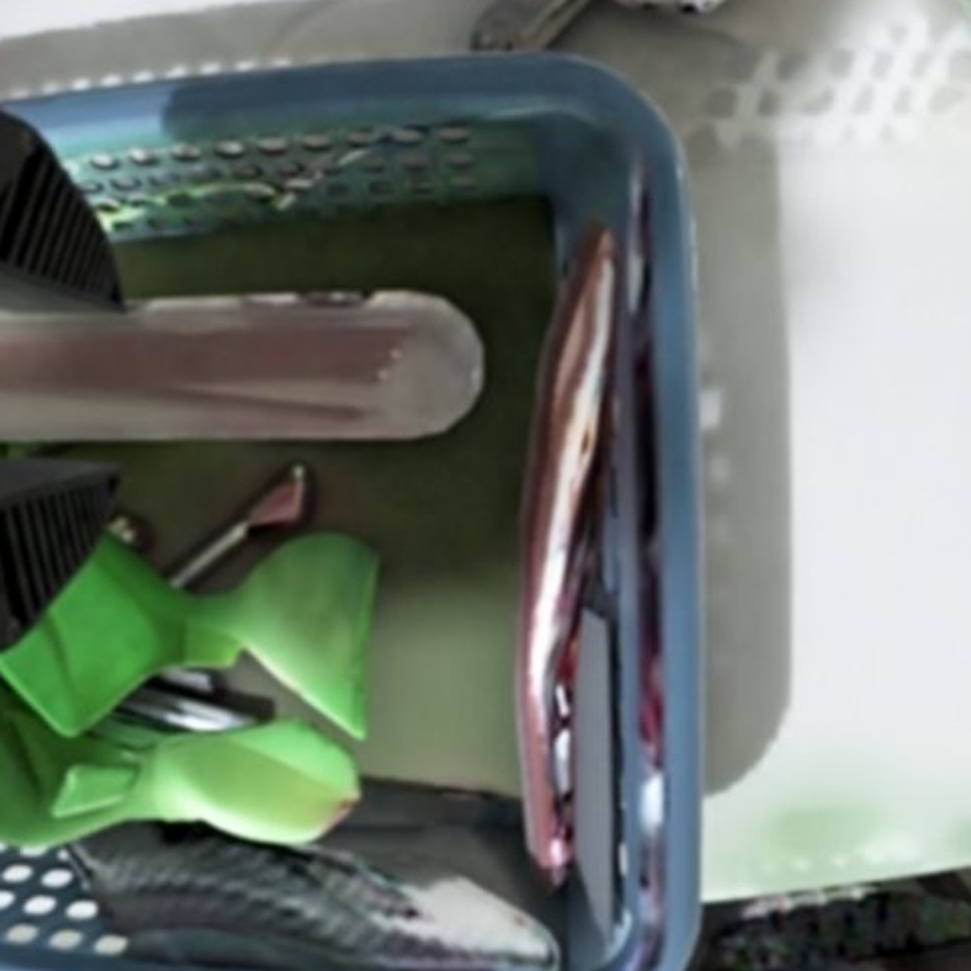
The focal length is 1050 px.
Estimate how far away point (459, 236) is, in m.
0.259
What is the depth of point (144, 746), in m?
0.256
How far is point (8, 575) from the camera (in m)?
0.147
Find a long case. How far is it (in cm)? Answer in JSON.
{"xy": [427, 349], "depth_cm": 23.8}
